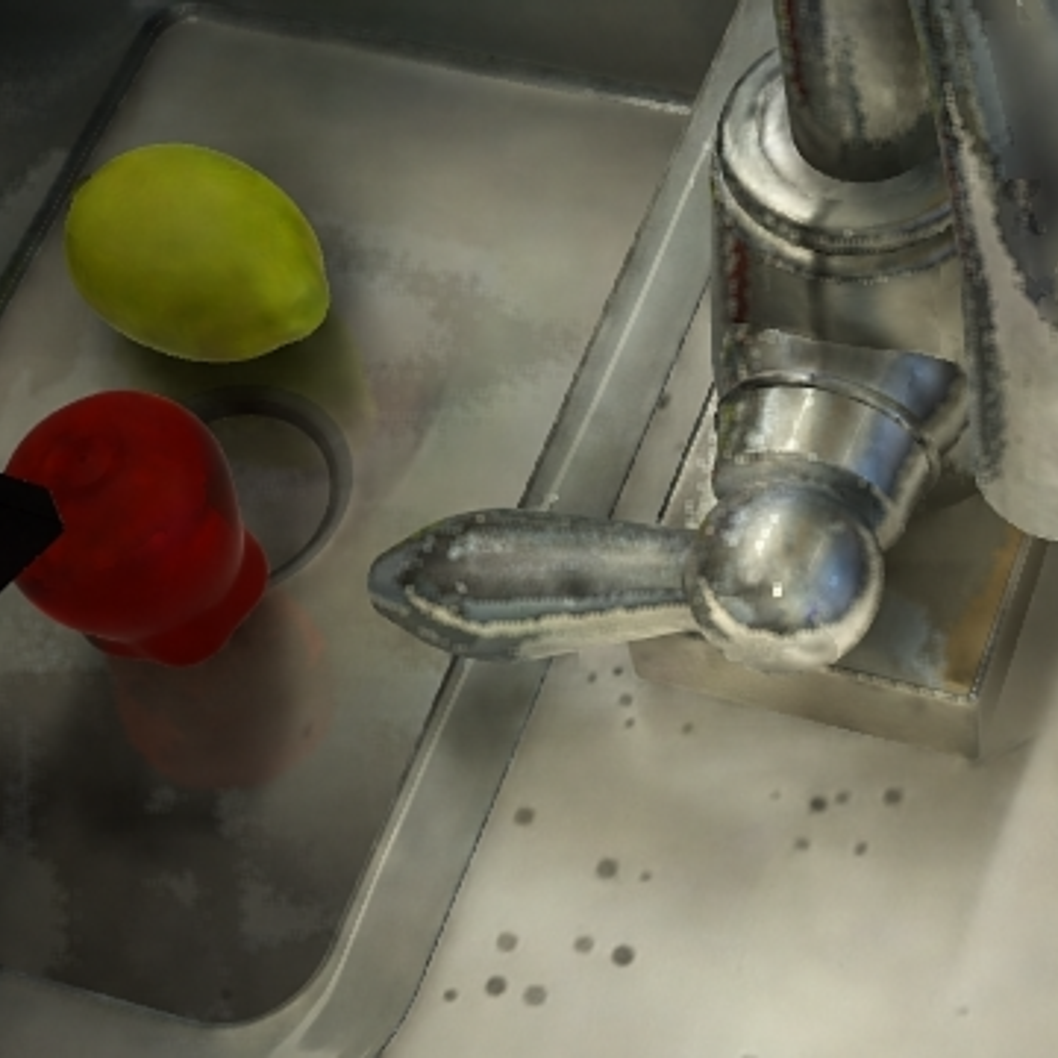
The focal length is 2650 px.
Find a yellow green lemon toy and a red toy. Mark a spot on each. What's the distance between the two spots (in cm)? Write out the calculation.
Yellow green lemon toy: at (157, 239), depth ≈ 46.6 cm
Red toy: at (154, 574), depth ≈ 42.4 cm
Gap in the image plane ≈ 5.9 cm
Depth gap = 46.6 - 42.4 = 4.2 cm
Straight-line distance = √(gap in the image plane² + depth gap²) = √(5.9² + 4.2²) = 7.2 cm
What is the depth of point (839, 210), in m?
0.318
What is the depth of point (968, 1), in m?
0.198
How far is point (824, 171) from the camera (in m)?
0.320
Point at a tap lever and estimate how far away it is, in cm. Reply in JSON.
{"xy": [518, 586], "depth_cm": 34.1}
